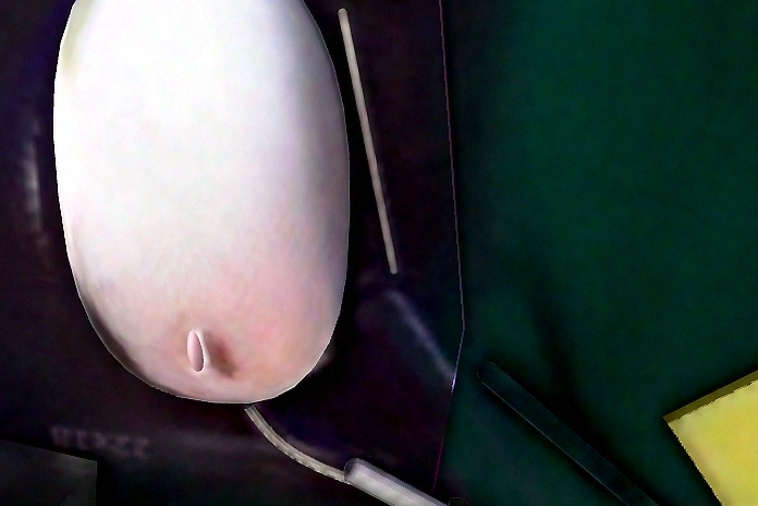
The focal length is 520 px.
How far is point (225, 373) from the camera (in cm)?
13.7
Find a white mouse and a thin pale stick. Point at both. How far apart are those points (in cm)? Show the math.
White mouse: at (203, 261), depth ≈ 12.0 cm
Thin pale stick: at (362, 117), depth ≈ 13.3 cm
Difference across the image ≈ 5.1 cm
Depth difference = 13.3 − 12.0 = 1.3 cm
Distance = √(difference across the image² + depth difference²) = √(5.1² + 1.3²) = 5.3 cm
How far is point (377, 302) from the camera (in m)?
0.152
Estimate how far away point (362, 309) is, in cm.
15.3
